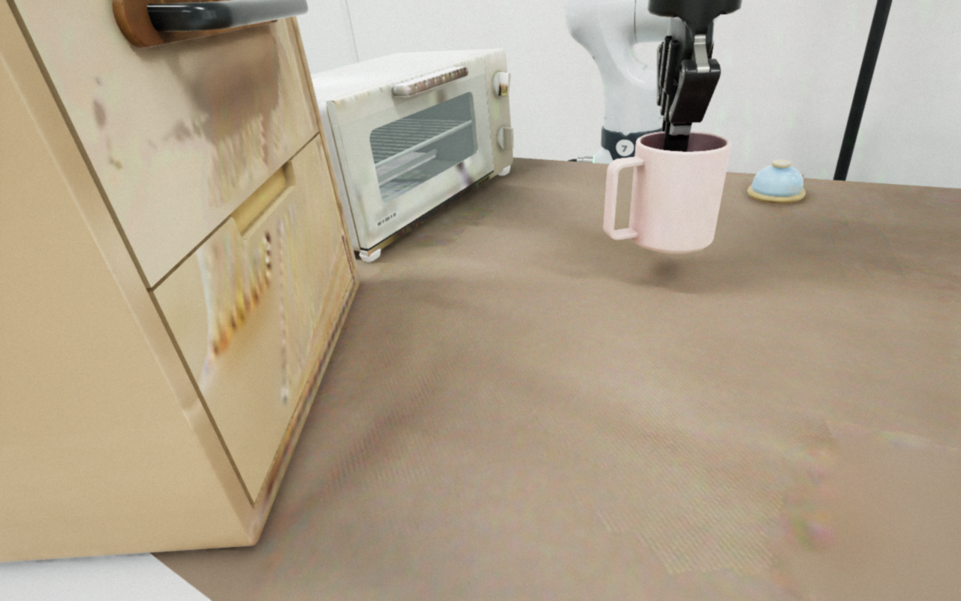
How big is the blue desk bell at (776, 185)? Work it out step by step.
Physical size ≈ 5.6 cm
Edge pixels: (776, 160), (776, 203)
Size in pixels = 203 − 160 = 43 px
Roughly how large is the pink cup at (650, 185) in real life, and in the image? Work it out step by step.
Physical size ≈ 10.2 cm
Edge pixels: (606, 177), (720, 199)
Size in pixels = √((720 − 606)² + (199 − 177)²) = 116 px
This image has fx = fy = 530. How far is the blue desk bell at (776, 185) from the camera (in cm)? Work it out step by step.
Depth = focal length × physical size / size in pixels = 530 × 5.6 / 43 = 69.0 cm
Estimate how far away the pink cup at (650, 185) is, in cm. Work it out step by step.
Depth = focal length × physical size / size in pixels = 530 × 10.2 / 116 = 46.6 cm
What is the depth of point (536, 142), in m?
1.59
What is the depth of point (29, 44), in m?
0.19
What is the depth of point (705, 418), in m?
0.37
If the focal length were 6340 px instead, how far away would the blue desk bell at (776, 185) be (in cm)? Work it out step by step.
Depth = focal length × physical size / size in pixels = 6340 × 5.6 / 43 = 825.7 cm
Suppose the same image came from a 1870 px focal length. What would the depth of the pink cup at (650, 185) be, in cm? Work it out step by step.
Depth = focal length × physical size / size in pixels = 1870 × 10.2 / 116 = 164.4 cm
